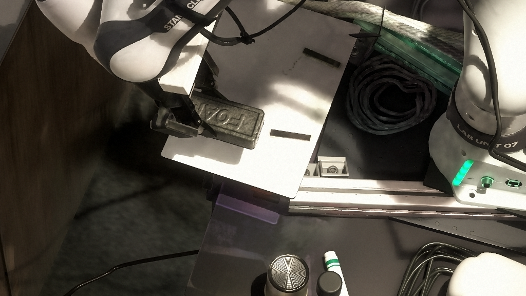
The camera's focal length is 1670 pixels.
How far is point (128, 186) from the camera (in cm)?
331.2
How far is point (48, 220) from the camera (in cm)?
305.5
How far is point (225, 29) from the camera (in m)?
2.45
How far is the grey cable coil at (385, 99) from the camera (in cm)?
247.5
